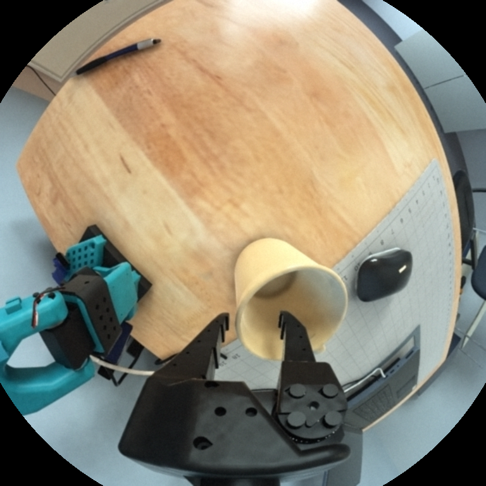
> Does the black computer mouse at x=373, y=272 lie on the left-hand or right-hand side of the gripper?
right
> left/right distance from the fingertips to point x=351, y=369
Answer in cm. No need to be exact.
right by 21
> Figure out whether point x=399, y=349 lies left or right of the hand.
right
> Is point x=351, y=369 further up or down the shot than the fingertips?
Down
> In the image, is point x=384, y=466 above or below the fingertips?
Below
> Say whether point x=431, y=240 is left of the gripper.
No
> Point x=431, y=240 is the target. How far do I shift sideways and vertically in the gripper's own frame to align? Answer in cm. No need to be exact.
right by 33 / up by 2
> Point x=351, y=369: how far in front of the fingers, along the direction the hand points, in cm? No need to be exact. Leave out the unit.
10
